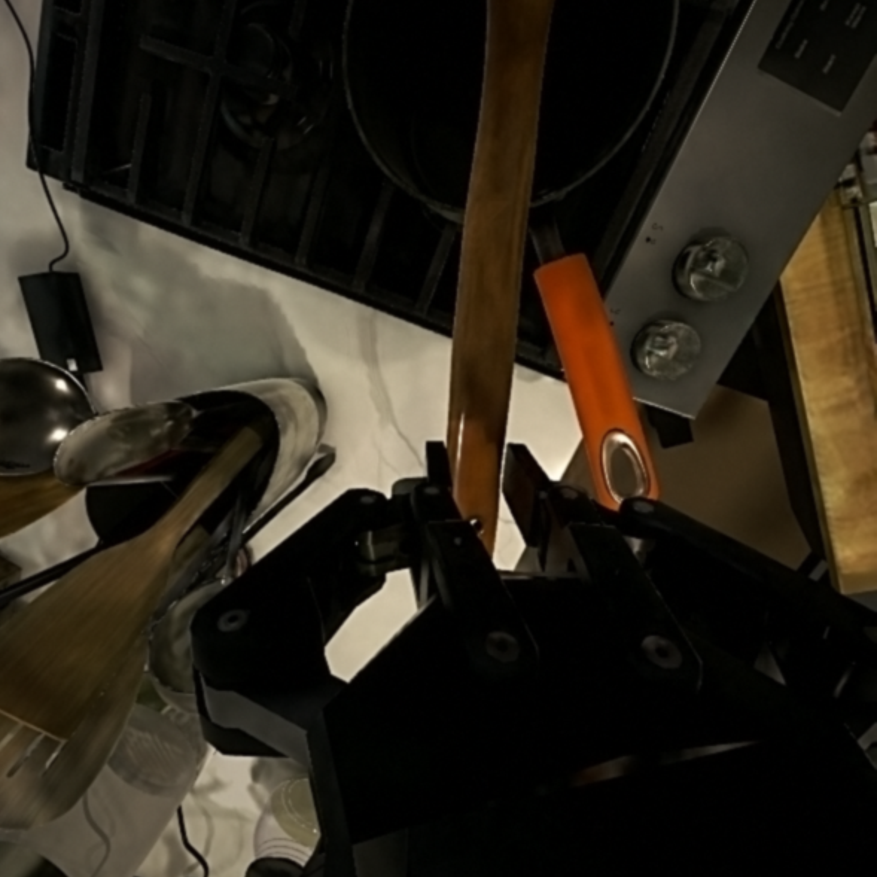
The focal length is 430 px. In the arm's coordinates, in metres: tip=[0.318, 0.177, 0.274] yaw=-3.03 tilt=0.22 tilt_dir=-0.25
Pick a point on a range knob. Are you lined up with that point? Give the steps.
Range knob: at (658, 359)
Going straight down, the gripper lands at: (483, 372)
Error right in the picture ≈ 0.143 m
Error up in the picture ≈ 0.022 m
Picture right, in the arm's axes = (cos(yaw), sin(yaw)) = (cos(-3.03), sin(-3.03)) = (-0.994, -0.111)
Picture up, in the arm's axes = (-sin(yaw), cos(yaw)) = (0.111, -0.994)
Move = error right × picture right + error up × picture up = 0.143 × (-0.994, -0.111) + 0.022 × (0.111, -0.994) = (-0.140, -0.038) m
Target = tip + move = (0.318, 0.177) + (-0.140, -0.038) = (0.178, 0.139) m
Distance to move = √((-0.140)² + (-0.038)²) = 0.145 m
Lined up (within 0.02 m)? 0.145 ≥ 0.02, so no
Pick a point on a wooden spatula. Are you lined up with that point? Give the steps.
Wooden spatula: at (63, 630)
Going straight down, the gripper lands at: (483, 372)
Error right in the picture ≈ -0.200 m
Error up in the picture ≈ -0.108 m
Picture right, in the arm's axes = (cos(yaw), sin(yaw)) = (cos(-3.03), sin(-3.03)) = (-0.994, -0.111)
Picture up, in the arm's axes = (-sin(yaw), cos(yaw)) = (0.111, -0.994)
Move = error right × picture right + error up × picture up = -0.200 × (-0.994, -0.111) + (-0.108) × (0.111, -0.994) = (0.187, 0.130) m
Target = tip + move = (0.318, 0.177) + (0.187, 0.130) = (0.505, 0.307) m
Distance to move = √(0.187² + 0.130²) = 0.228 m
Lined up (within 0.02 m)? 0.228 ≥ 0.02, so no
